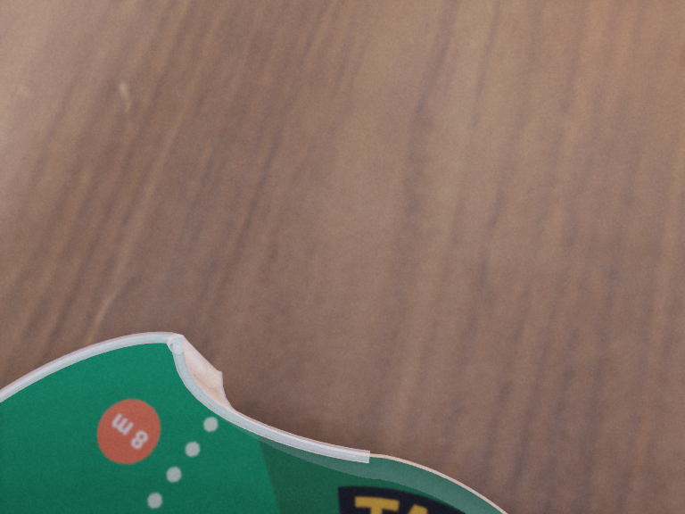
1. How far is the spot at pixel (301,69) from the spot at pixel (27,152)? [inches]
Approx. 2.3 inches
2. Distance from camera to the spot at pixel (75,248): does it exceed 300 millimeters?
No
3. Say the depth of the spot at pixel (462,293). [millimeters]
Approx. 141 millimeters
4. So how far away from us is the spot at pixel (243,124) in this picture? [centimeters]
Approx. 15.3 centimeters
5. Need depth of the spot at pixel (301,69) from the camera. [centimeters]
Approx. 15.6 centimeters
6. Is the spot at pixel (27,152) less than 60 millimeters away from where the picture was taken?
No
